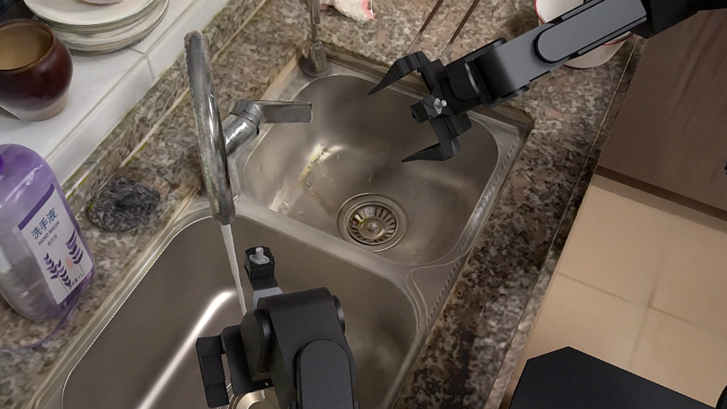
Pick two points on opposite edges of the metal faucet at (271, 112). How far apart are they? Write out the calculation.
Actual span ≈ 11.3 cm
Opposite edges: (228, 110), (312, 114)
Span in the image = √((312 - 228)² + (114 - 110)²) = 84 px
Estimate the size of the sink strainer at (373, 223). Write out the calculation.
Actual span ≈ 8.2 cm
Opposite edges: (347, 223), (398, 223)
Span in the image = 398 - 347 = 51 px
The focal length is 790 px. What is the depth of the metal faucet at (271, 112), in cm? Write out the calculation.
Depth = focal length × actual span / span in the image = 790 × 11.3 / 84 = 106.3 cm
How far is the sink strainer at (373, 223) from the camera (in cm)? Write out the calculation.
Depth = focal length × actual span / span in the image = 790 × 8.2 / 51 = 127.0 cm
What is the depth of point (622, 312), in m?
1.840
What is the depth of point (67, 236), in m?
0.875
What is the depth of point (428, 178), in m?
1.291
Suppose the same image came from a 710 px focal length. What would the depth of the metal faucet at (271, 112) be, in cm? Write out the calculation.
Depth = focal length × actual span / span in the image = 710 × 11.3 / 84 = 95.5 cm
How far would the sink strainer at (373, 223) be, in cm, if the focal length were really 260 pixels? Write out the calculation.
Depth = focal length × actual span / span in the image = 260 × 8.2 / 51 = 41.8 cm
